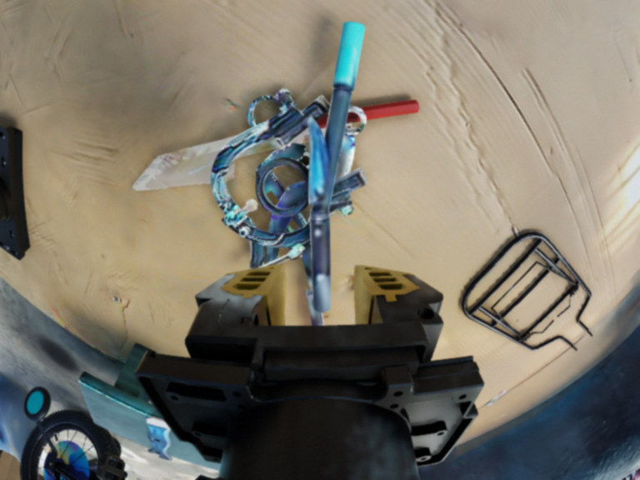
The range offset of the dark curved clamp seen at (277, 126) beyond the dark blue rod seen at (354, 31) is 4.3 cm.
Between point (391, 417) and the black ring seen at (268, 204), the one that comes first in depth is point (391, 417).
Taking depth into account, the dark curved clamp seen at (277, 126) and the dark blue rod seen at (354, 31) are 8.8 cm apart.
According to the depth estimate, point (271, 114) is 22.4 cm from the camera.
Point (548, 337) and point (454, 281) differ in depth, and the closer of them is point (454, 281).
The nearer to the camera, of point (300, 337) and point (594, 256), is point (300, 337).
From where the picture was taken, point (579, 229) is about 27.6 cm away.
